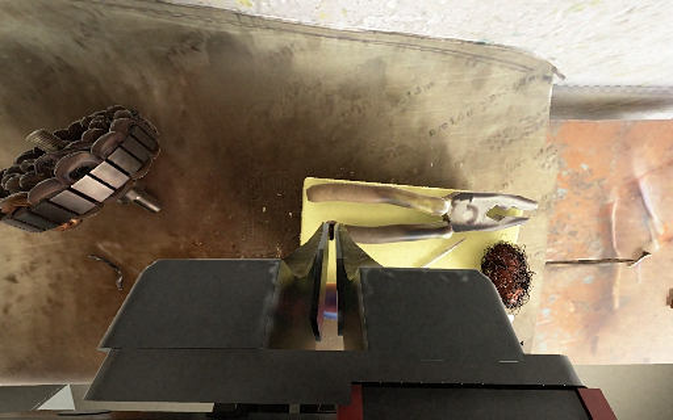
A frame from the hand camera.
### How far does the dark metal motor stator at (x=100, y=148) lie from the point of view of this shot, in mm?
168 mm

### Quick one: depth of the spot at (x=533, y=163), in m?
0.267 m

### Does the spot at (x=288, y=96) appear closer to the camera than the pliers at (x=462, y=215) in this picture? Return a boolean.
false

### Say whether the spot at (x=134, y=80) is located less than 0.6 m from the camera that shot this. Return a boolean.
true

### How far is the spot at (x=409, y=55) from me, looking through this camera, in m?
0.219 m

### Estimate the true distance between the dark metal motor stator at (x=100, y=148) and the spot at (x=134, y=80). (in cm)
12.2 cm

